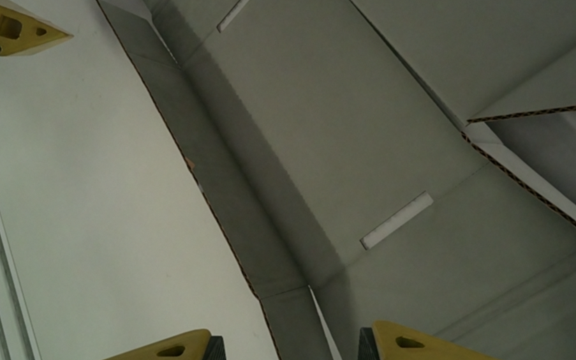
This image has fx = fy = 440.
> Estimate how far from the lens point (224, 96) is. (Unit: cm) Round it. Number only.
23
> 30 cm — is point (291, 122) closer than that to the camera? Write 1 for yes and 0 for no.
1
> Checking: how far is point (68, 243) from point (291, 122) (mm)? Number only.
190
